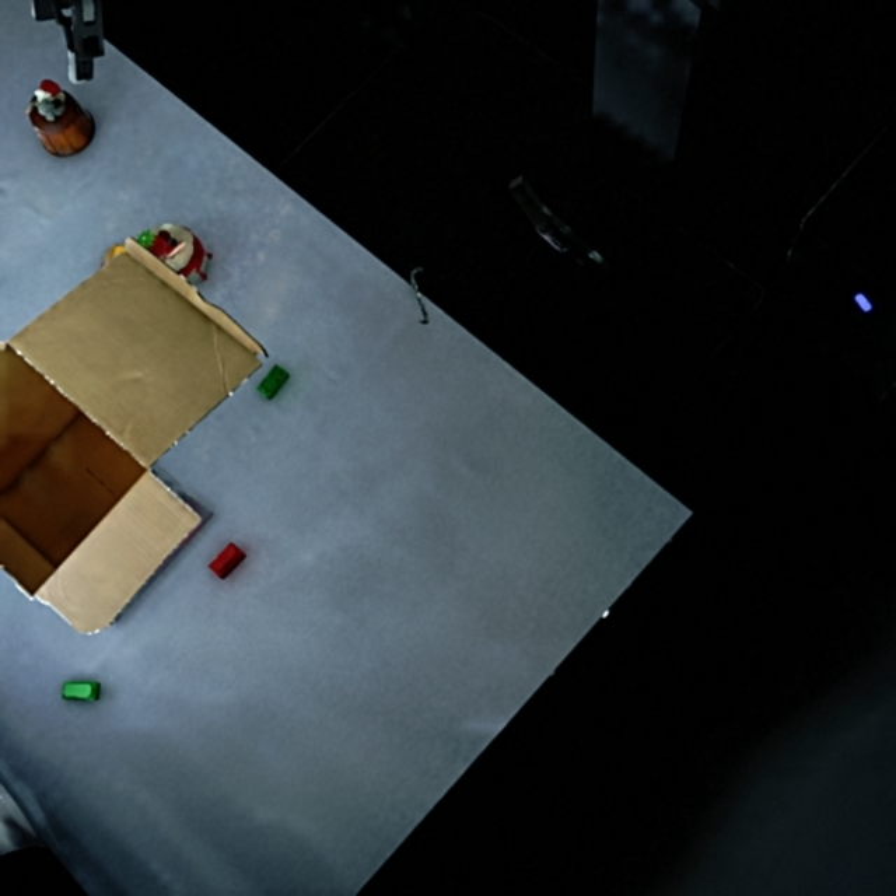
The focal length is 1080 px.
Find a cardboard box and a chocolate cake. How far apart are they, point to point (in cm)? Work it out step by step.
Cardboard box: pixel (81, 556), depth: about 86.7 cm
Chocolate cake: pixel (55, 128), depth: about 113.6 cm
Gap in the image plane: about 43.9 cm
Depth gap = 113.6 - 86.7 = 26.9 cm
Total distance = sqrt(gap in the image plane^2 + depth gap^2) = sqrt(43.9^2 + 26.9^2) = 51.5 cm
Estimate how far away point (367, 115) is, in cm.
174.5
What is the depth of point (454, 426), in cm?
104.4
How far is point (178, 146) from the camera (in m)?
1.17
